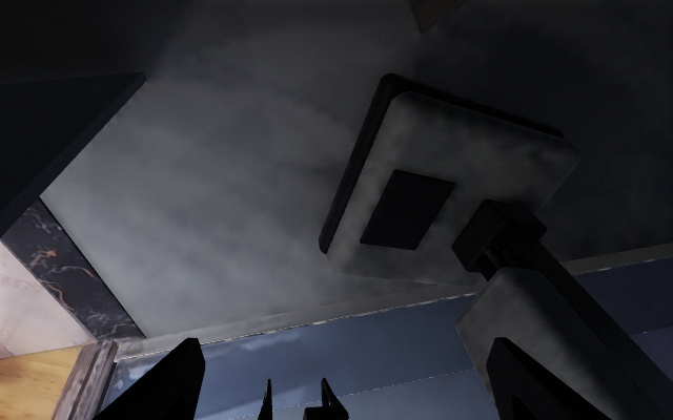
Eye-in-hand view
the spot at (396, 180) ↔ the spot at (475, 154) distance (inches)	6.6
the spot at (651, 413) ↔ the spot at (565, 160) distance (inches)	19.7
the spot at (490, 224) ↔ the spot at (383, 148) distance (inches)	11.5
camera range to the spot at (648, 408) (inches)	14.8
